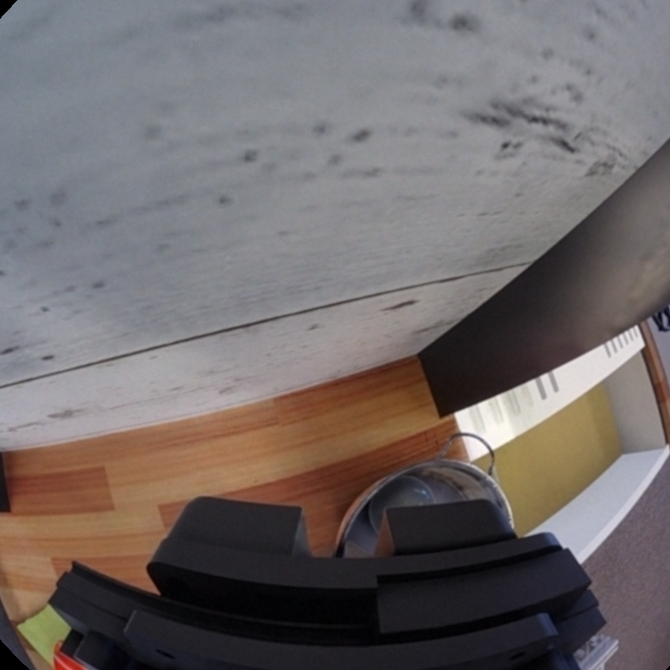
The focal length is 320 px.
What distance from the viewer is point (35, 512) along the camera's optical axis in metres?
0.127

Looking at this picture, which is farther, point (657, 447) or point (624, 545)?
point (624, 545)

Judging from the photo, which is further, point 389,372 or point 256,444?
point 389,372

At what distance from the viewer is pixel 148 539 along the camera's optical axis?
143 millimetres

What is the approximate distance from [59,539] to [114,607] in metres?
0.207

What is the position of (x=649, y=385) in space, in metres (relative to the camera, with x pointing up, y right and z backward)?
(-0.068, 0.403, -0.268)

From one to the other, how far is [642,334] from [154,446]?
1.687ft

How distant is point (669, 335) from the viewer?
0.287 meters

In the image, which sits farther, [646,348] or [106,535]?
[646,348]

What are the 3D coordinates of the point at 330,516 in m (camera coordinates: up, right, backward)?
(-0.106, -0.004, -0.168)

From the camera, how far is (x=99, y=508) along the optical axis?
0.142 m

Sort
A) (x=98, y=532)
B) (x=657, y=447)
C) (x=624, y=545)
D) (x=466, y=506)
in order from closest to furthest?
(x=466, y=506) → (x=98, y=532) → (x=657, y=447) → (x=624, y=545)

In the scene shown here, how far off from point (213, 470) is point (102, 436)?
77 millimetres

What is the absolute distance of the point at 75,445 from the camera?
0.497 feet

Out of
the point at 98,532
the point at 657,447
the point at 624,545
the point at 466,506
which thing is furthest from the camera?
the point at 624,545

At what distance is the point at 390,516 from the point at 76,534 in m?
0.220

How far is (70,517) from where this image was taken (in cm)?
13.4

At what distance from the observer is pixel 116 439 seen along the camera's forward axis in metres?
0.160

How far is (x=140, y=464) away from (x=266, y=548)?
0.169 metres

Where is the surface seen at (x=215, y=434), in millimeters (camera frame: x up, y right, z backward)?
(-58, -70, -173)

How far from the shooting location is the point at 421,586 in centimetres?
3.0

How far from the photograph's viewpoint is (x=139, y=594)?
0.096ft

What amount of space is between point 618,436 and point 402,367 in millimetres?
403
